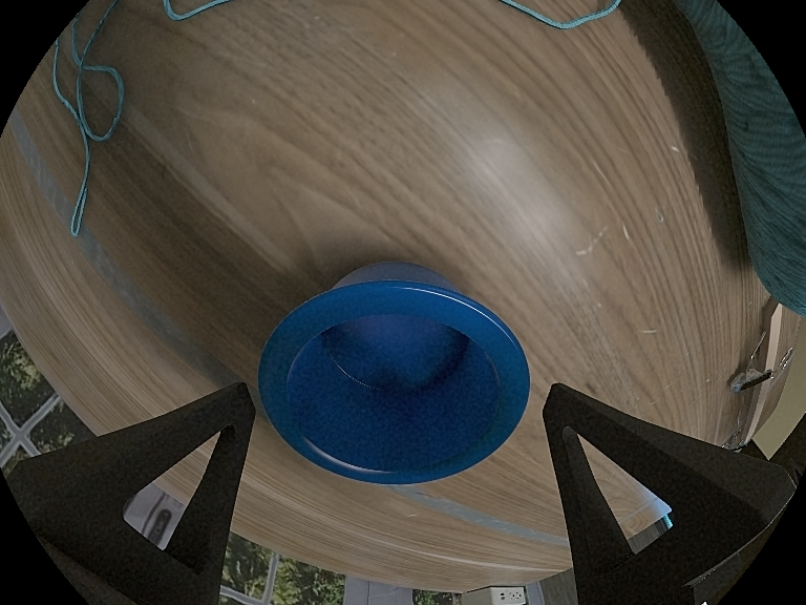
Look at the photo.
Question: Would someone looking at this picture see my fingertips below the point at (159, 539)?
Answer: no

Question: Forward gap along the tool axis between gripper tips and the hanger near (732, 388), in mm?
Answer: 33

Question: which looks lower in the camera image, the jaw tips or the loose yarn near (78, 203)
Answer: the jaw tips

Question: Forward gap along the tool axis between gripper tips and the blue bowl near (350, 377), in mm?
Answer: 38

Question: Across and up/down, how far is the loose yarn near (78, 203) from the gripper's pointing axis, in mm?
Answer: 179 left / 79 up

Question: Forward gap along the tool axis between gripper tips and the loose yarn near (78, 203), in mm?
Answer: 36

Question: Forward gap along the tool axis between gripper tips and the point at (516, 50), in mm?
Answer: 40

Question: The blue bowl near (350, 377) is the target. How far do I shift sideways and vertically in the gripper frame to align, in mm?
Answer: 22 left / 19 down

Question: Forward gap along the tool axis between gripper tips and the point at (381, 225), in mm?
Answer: 40

